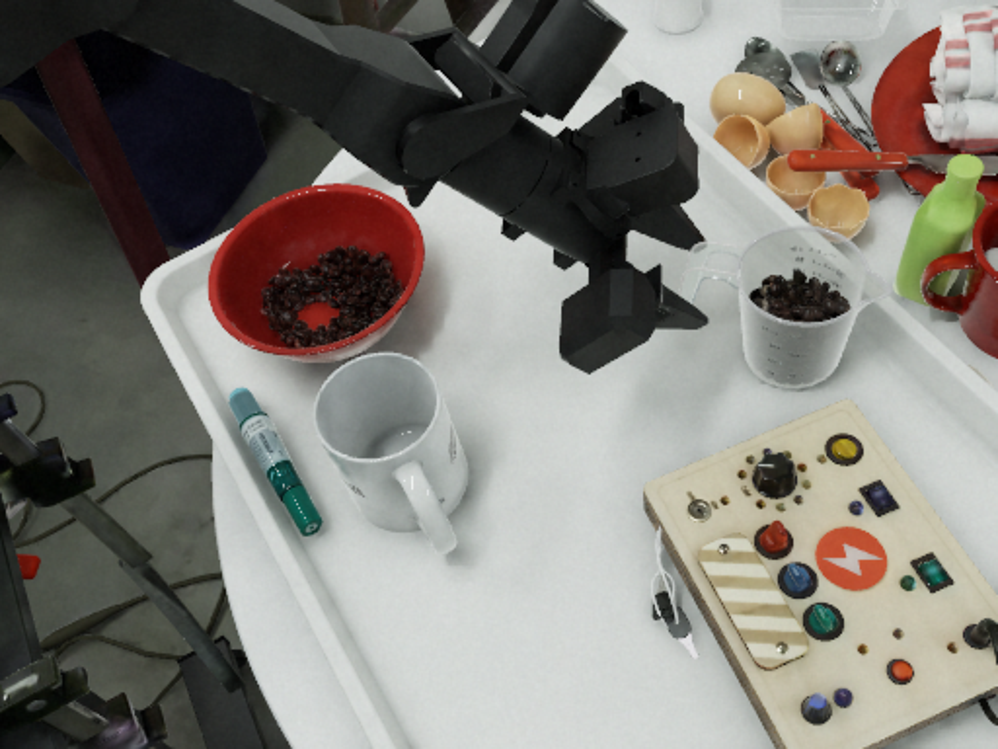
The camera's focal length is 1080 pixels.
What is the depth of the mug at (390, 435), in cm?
69.0
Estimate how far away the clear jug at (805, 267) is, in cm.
69.9
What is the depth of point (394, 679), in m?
0.666
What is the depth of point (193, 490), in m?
1.645
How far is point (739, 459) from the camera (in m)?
0.681
